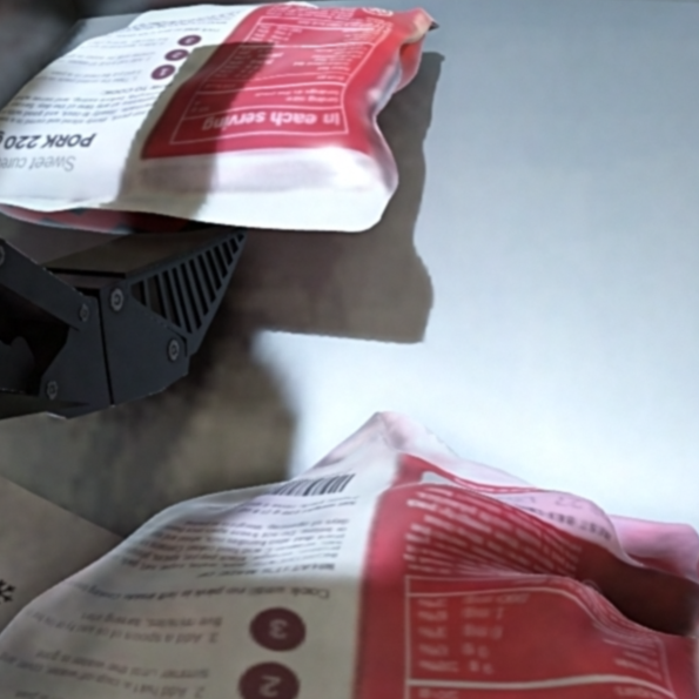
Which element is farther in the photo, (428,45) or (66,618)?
(428,45)

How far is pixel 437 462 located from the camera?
156mm

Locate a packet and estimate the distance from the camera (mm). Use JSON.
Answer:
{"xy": [190, 128], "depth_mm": 172}

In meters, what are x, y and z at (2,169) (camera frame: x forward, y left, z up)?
(0.189, 0.101, 0.046)

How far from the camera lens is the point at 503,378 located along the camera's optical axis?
176mm

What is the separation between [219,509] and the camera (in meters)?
0.144

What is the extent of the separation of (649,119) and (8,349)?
20.3 centimetres

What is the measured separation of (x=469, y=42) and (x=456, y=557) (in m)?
0.205

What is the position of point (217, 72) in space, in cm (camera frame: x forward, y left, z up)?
(18.9, 3.8, 7.5)

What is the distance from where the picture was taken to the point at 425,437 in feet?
0.542

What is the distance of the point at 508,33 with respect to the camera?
255mm

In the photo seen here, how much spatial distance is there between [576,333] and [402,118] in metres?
0.102

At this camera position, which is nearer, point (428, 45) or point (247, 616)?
point (247, 616)

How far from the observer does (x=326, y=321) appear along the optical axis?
0.194 metres

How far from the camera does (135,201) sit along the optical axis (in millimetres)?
167

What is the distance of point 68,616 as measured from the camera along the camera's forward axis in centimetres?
12.0

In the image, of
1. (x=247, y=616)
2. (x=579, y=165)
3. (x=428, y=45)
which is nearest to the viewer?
(x=247, y=616)

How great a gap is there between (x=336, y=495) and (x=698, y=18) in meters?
0.237
